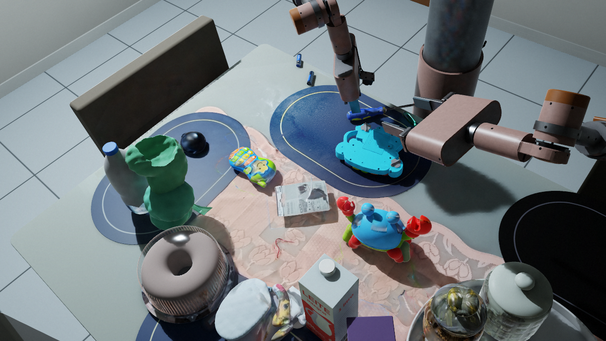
Q1. Tell me if the jar lid at (536, 295) is nearer to the camera than 0.38 m.
A1. no

Q2. In terms of distance to the camera, which is greater: the cake container at (174, 260) or the milk carton at (325, 292)?
A2. the cake container

Q3. How far from the camera would you say the blue toy crab at (379, 232) is?
A3. about 0.95 m

Q4. Estimate the camera's range to the surface at (445, 306).
A4. about 0.81 m

Q5. Give me the range from the camera to the surface at (354, 309).
A5. about 0.86 m

